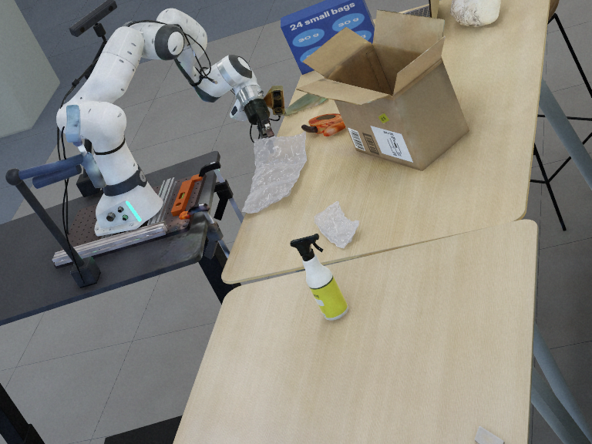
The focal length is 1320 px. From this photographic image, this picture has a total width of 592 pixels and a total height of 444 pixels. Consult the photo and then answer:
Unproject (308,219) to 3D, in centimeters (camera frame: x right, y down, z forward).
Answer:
(3.7, -0.8, 388.2)

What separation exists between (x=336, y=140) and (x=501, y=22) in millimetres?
727

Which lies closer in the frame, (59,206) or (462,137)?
(462,137)

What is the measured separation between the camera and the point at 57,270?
13.033ft

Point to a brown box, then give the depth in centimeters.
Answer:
(397, 84), 368.2 centimeters

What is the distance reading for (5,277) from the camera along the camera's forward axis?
4074 mm

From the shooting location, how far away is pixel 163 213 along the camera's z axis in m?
3.938

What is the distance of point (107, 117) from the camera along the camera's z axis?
370.1 cm

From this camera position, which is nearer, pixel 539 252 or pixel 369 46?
pixel 369 46

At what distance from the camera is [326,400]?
3.150 metres

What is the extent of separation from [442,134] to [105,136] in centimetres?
97.2

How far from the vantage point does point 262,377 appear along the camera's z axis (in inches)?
131.15

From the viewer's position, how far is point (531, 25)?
432.6 cm

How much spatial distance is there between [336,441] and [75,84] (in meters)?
1.433

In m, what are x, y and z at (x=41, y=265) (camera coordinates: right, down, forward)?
(-0.780, 0.133, 4.044)

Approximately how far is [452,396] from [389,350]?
27.8 cm

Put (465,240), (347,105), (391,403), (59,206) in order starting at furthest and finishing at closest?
(59,206) > (347,105) > (465,240) > (391,403)

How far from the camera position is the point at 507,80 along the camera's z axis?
4088mm
